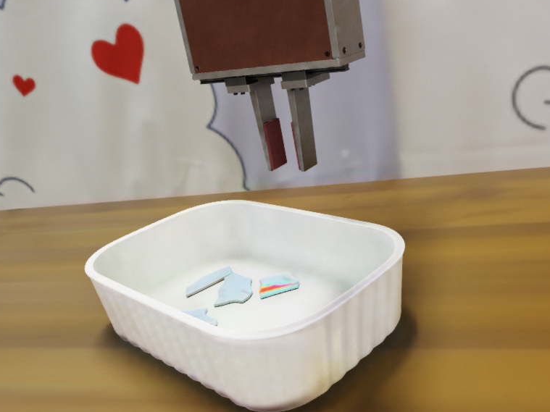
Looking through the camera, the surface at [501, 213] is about fifty-six centimetres away.
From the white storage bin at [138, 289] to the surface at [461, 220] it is thirty-two centimetres.
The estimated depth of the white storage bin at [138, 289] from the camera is fifty-one centimetres.
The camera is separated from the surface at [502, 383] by thirty-three centimetres.
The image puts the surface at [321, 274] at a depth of forty-nine centimetres.
